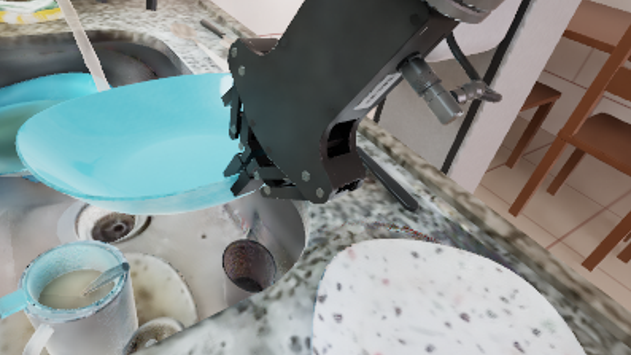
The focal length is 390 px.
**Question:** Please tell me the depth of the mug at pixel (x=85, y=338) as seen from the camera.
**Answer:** ~308 millimeters.

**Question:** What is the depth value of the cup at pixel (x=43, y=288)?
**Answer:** ~327 millimeters.

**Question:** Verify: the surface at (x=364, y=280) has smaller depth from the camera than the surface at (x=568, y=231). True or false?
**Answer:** True.

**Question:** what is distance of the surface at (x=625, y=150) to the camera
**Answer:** ~1535 millimeters.

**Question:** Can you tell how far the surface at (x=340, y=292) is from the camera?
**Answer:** ~285 millimeters.

